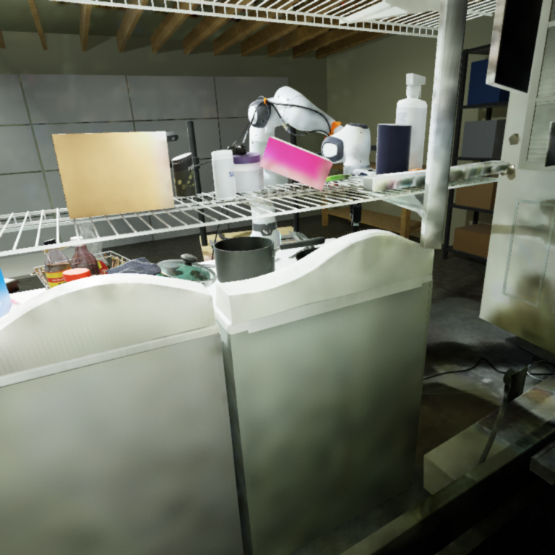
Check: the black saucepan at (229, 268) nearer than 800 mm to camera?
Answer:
no
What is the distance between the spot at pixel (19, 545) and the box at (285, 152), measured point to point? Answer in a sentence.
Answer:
My estimate is 1069 mm.
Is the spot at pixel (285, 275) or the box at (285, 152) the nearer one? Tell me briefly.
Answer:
Closer: the box at (285, 152)
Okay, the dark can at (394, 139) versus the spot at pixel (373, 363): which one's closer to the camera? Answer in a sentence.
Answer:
I'd say the dark can at (394, 139).
